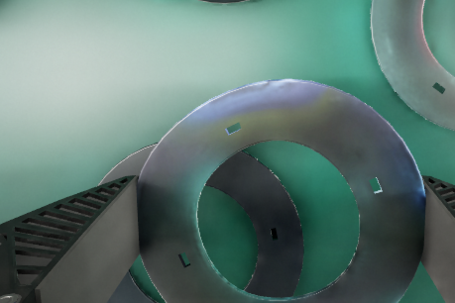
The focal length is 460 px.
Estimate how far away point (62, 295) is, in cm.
10.5
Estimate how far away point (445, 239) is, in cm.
13.1
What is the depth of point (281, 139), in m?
0.148
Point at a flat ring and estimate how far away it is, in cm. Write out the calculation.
Location: (399, 176)
Edges: (137, 191), (424, 191)
Span in the image = 424 − 137 = 287 px
True span ≈ 9.5 cm
Distance from the camera = focal length × true span ÷ span in the image = 460 × 9.5 ÷ 287 = 15.2 cm
